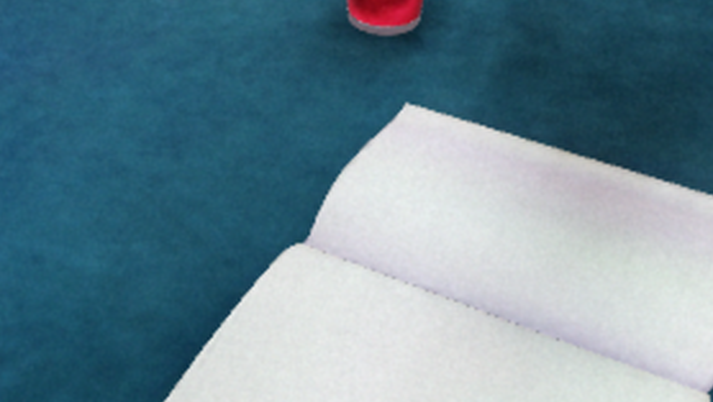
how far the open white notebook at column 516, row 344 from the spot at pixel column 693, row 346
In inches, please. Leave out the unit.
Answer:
3.1
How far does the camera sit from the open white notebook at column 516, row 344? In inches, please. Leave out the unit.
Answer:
16.1
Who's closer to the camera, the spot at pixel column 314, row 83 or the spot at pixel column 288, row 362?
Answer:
spot at pixel column 288, row 362
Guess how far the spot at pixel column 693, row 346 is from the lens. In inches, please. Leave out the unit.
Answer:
16.3
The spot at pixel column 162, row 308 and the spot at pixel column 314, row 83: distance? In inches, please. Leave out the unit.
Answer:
8.5
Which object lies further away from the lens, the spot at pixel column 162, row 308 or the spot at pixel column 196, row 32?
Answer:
spot at pixel column 196, row 32
